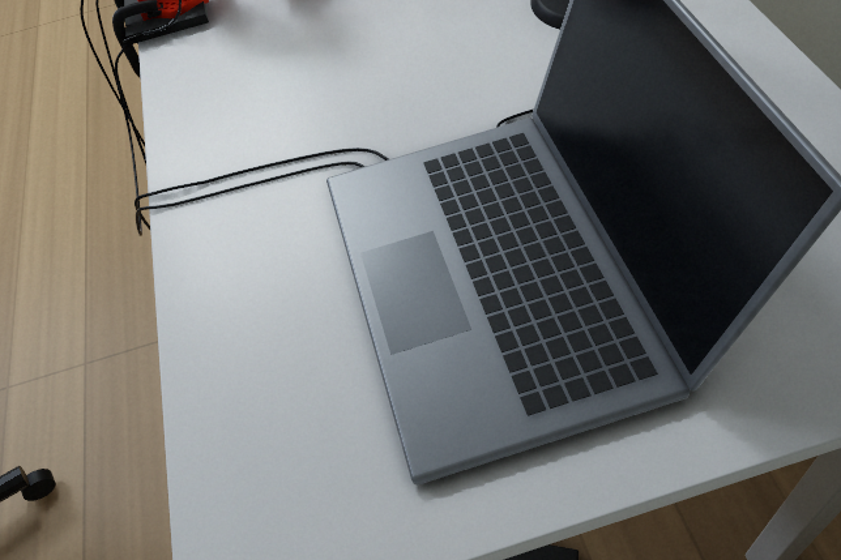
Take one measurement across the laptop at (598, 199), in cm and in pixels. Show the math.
Physical size ≈ 35.4 cm
Edge pixels: (389, 402), (739, 64)
Size in pixels = √((739 - 389)² + (402 - 64)²) = 487 px
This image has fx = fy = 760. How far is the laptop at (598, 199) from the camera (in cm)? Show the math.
Depth = focal length · physical size / size in pixels = 760 · 35.4 / 487 = 55.2 cm
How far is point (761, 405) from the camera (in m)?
0.567
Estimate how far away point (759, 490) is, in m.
1.220
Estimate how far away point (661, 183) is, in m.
0.576
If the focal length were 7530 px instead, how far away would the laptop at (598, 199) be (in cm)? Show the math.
Depth = focal length · physical size / size in pixels = 7530 · 35.4 / 487 = 547.4 cm
